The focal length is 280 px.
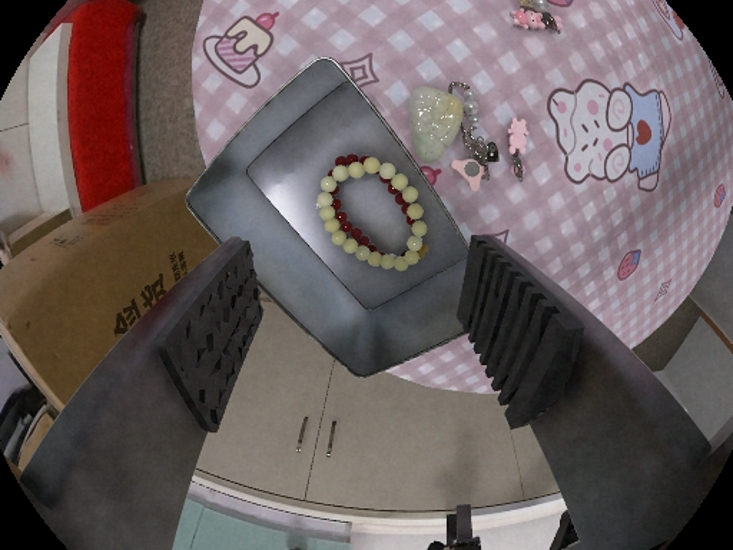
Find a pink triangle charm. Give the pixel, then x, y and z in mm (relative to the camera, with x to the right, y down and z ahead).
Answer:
[470,171], at (64, -64, 156)

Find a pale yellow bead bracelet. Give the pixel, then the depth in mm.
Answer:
(385, 171), 149 mm

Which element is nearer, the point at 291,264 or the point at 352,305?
the point at 291,264

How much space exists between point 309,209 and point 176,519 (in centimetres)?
17.9

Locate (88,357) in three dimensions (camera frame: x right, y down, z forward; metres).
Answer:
(-0.593, 0.175, 0.364)

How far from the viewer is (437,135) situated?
0.473 ft

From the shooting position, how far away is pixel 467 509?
324mm

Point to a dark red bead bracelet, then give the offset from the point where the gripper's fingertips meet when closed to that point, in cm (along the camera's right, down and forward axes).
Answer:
[358,232], offset (-0.5, -2.8, 11.0)

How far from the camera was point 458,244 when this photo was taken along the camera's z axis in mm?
188

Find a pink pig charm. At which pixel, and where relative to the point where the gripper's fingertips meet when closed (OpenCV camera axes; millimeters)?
(527,19), offset (98, -155, 28)

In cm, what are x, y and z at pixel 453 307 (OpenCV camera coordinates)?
(5.3, 2.0, 16.3)

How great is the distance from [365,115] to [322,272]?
0.110 metres

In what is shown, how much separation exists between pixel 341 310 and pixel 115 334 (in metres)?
0.638

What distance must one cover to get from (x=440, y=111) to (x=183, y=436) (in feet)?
0.566

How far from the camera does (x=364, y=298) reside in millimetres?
218

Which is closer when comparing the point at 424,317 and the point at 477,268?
the point at 477,268

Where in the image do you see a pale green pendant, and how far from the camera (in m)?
(437,129), 0.142 m

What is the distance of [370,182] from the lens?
0.171m

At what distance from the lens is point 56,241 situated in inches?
14.54

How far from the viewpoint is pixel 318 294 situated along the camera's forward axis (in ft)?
0.583

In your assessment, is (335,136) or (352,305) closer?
(335,136)

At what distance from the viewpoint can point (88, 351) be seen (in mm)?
366
